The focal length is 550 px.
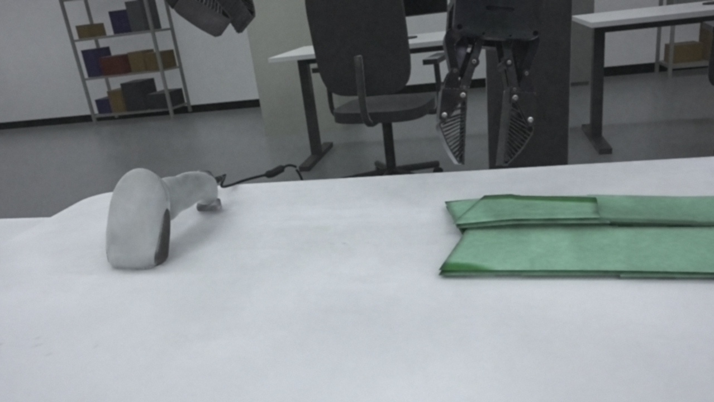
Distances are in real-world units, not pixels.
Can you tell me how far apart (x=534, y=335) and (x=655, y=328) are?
7.6 cm

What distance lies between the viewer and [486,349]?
0.359 m

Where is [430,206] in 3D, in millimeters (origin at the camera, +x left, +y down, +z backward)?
(-81, 6, -612)

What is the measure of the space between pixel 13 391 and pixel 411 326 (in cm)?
27.8

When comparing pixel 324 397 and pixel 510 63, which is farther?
pixel 510 63

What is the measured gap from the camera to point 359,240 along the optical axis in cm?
54.7

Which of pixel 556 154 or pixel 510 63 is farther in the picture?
pixel 556 154

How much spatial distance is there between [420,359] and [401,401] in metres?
0.041

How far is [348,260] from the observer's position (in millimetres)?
508

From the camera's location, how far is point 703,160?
0.647m

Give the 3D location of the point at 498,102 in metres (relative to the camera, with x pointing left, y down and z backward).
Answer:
(-0.264, -0.185, -1.035)

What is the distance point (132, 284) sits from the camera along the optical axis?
1.684ft

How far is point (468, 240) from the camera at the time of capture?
49.5 centimetres

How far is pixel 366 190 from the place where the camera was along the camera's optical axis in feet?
2.258

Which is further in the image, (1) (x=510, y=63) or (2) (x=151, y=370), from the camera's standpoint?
(1) (x=510, y=63)

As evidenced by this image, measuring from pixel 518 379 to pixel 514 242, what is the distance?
17.3 cm

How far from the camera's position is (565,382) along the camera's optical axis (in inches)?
12.63
